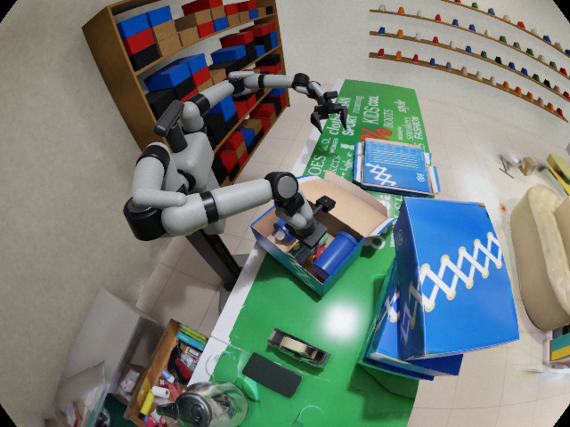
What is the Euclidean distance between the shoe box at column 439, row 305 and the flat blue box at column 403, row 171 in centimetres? 80.1
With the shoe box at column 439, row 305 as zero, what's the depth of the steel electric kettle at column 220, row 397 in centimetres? 11.1
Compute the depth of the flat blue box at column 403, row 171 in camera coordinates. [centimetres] 97.2
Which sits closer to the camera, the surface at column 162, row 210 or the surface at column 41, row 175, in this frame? surface at column 162, row 210
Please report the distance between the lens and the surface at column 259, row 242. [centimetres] 82.9
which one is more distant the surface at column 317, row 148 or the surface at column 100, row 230 surface at column 100, row 230
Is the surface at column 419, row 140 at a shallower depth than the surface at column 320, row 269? no
